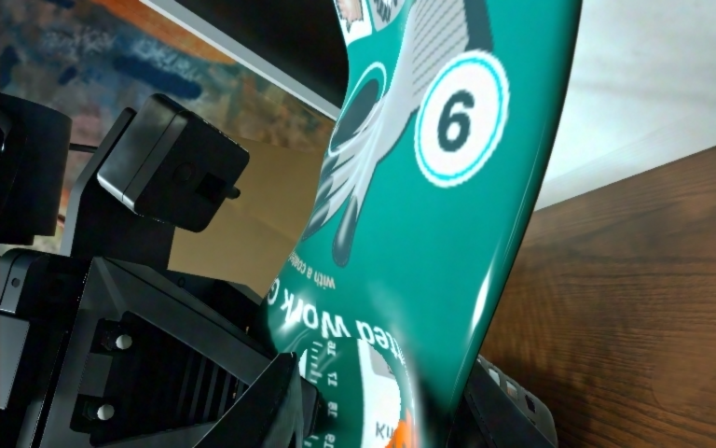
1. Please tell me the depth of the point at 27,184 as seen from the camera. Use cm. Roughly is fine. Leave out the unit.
20
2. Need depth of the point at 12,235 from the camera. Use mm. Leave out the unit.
209
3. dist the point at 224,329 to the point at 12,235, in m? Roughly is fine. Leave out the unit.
0.14
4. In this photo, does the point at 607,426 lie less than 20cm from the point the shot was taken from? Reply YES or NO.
NO.
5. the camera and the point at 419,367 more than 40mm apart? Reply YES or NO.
YES.
